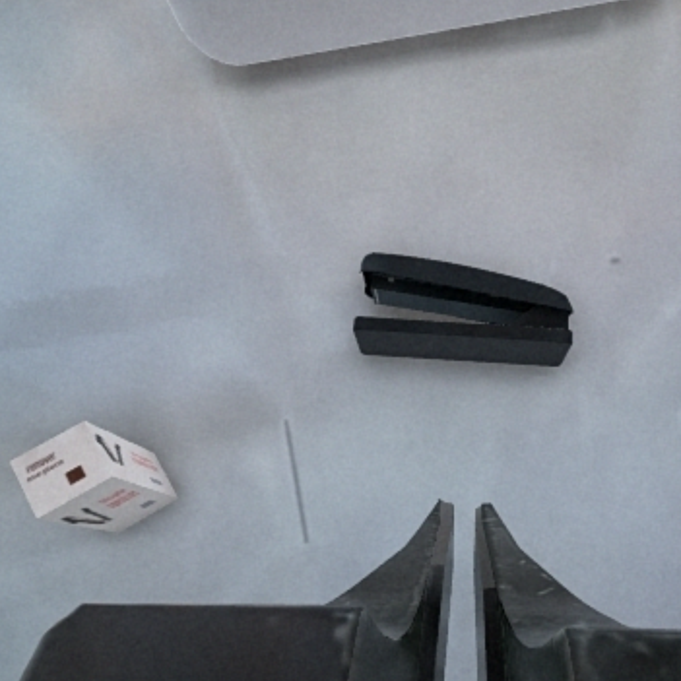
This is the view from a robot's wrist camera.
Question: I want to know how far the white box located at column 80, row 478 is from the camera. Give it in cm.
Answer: 25.3 cm

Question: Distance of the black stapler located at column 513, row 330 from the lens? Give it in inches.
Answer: 10.8 in

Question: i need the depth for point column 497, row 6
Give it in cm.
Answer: 39.1 cm

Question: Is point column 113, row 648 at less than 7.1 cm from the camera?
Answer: Yes

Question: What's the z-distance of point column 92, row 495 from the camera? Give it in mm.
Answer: 254 mm

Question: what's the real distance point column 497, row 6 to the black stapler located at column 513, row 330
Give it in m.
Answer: 0.233 m

